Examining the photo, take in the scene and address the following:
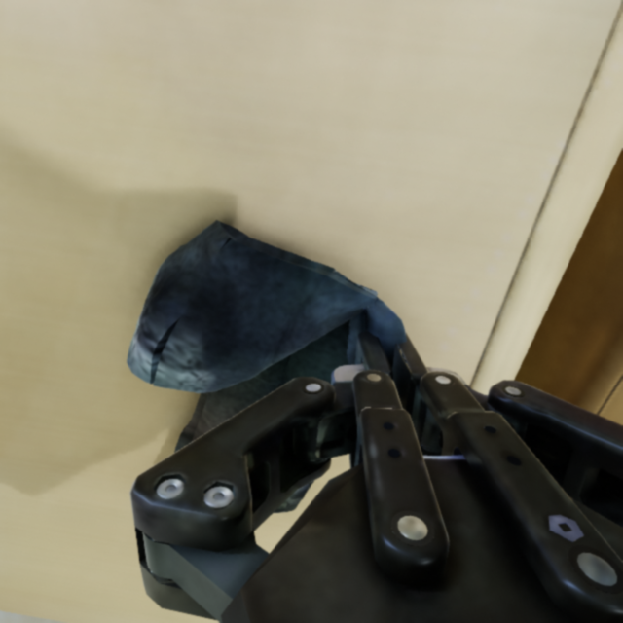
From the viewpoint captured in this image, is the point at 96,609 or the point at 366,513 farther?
the point at 96,609

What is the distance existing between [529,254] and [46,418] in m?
0.289

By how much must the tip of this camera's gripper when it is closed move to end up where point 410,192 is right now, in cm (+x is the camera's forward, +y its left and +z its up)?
(0.3, -1.3, 6.5)

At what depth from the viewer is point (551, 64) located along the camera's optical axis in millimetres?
146

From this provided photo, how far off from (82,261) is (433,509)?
19.6 centimetres

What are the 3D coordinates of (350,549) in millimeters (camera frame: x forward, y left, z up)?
(72, -7, -41)

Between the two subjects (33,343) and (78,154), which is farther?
(33,343)

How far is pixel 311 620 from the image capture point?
0.060 m

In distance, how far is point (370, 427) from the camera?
0.093 m

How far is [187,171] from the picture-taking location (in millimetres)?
177

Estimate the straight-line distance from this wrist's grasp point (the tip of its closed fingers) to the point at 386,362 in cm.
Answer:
3.2

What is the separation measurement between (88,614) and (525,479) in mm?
486

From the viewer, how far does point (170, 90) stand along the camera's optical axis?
162 mm

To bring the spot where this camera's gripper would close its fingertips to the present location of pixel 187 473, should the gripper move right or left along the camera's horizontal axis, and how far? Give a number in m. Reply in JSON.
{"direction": "left", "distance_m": 0.052}

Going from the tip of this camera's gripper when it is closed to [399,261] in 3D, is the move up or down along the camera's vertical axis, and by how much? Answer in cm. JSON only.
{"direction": "up", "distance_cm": 3.9}

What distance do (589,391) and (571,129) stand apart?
185mm

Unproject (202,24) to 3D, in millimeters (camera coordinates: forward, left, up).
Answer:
(150, 39, 102)

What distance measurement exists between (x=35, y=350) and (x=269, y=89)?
0.632 feet

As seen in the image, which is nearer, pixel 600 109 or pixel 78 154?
pixel 600 109

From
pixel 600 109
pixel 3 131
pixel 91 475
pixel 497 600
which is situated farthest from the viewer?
pixel 91 475

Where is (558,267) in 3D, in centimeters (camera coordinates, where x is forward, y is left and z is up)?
(17.9, -10.5, 1.9)

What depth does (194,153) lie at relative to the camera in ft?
0.568

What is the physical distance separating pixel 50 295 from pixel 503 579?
229mm

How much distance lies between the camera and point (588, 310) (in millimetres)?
282

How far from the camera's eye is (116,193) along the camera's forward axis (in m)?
0.185

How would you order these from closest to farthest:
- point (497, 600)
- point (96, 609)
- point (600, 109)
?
point (497, 600) → point (600, 109) → point (96, 609)

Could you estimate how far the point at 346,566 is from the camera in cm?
6.9
